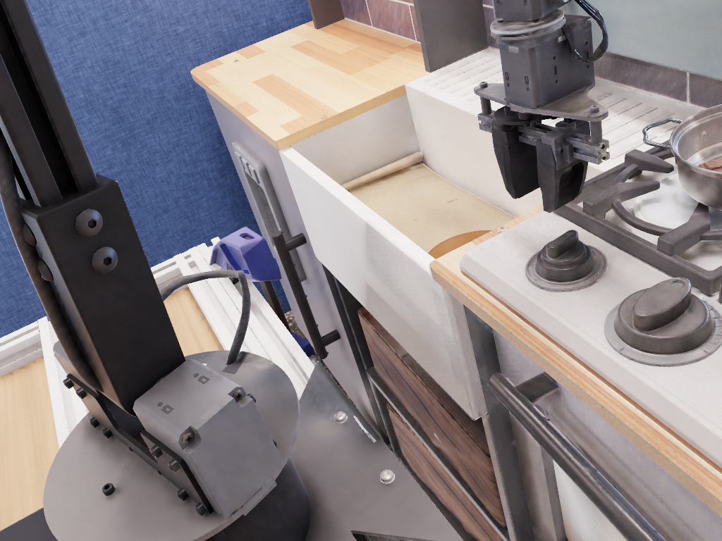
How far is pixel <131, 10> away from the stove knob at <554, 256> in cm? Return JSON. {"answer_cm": 84.5}
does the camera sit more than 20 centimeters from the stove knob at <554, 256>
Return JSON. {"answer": true}
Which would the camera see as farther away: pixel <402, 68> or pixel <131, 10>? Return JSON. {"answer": "pixel <131, 10>"}
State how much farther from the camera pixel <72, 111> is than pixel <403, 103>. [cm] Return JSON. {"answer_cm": 25.1}
